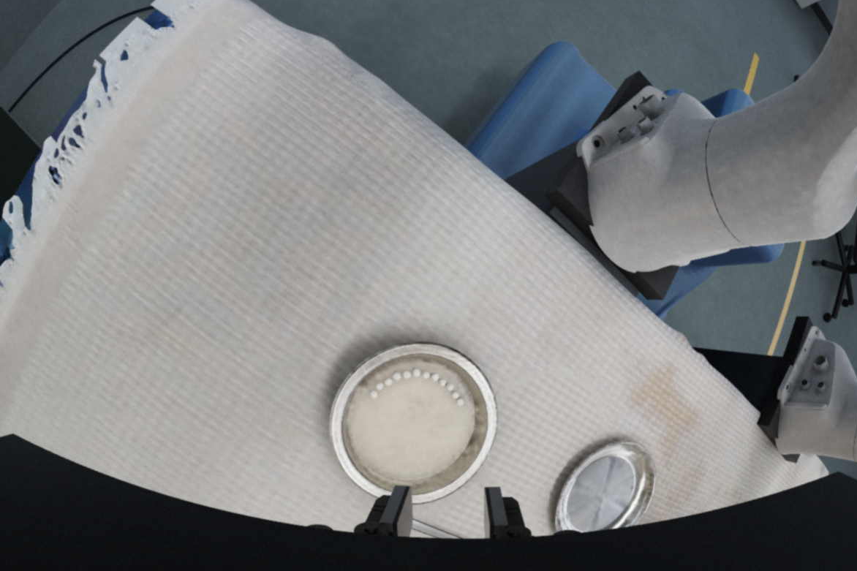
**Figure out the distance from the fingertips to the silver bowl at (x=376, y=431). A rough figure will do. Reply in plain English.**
Measured at the fingertips, my distance to the silver bowl at (x=376, y=431) is 17 centimetres.

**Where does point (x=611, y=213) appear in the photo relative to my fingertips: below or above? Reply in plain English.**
In the photo, point (x=611, y=213) is above the fingertips.

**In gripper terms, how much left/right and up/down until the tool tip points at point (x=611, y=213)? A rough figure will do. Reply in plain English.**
Lining the jaws up with point (x=611, y=213) requires a translation of 14 centimetres right and 17 centimetres up.

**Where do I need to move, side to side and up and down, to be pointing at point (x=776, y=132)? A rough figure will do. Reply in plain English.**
Aiming the tool tip at point (x=776, y=132) without moving forward requires 21 centimetres right and 19 centimetres up.

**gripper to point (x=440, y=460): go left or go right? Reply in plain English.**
For alignment with point (x=440, y=460), the direction of travel is left.

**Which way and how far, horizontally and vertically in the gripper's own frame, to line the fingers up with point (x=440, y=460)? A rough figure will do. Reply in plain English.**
The alignment correction needed for point (x=440, y=460) in gripper coordinates is 1 centimetre left and 5 centimetres down.

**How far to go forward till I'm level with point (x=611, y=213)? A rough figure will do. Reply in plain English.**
The fingertips would come level with point (x=611, y=213) after a forward move of 20 centimetres.

